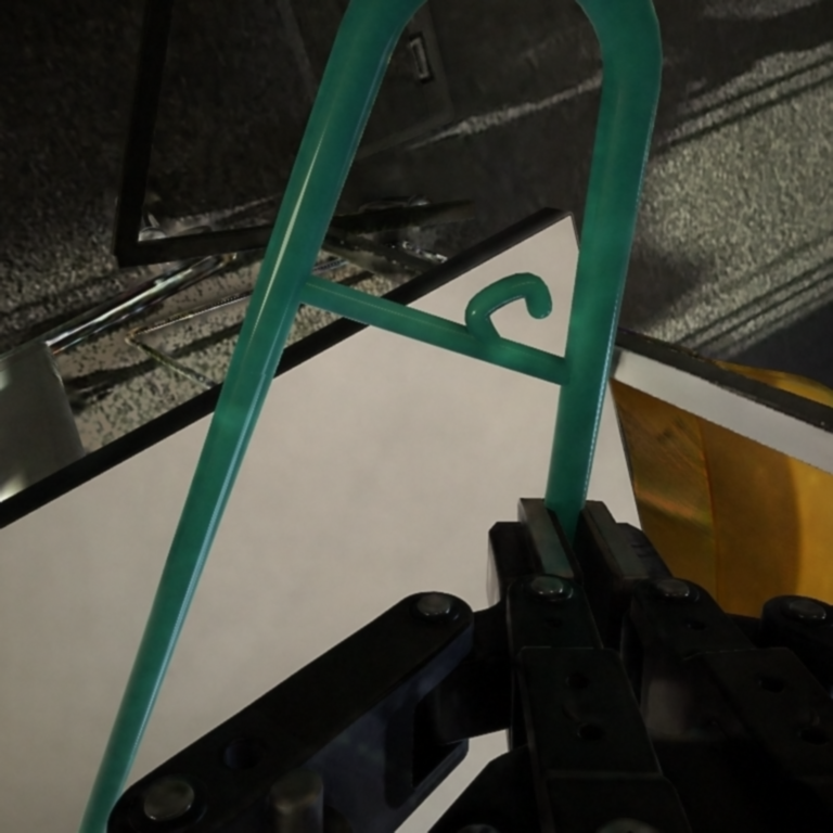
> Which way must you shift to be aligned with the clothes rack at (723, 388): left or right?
right
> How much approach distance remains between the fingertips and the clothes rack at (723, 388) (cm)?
around 26.8 cm
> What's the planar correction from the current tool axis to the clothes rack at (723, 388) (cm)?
right: 14.6 cm; down: 3.7 cm
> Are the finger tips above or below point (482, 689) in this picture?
above
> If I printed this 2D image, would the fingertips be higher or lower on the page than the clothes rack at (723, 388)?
lower
